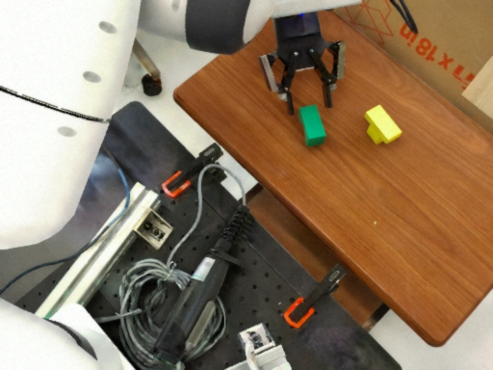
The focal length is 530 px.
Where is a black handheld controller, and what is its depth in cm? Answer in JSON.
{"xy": [199, 289], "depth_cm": 71.3}
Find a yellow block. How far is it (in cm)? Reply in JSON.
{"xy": [377, 120], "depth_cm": 86.1}
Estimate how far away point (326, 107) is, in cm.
88.4
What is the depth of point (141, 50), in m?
1.72
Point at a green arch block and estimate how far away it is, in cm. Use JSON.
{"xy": [312, 116], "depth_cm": 88.1}
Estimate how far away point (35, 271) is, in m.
0.78
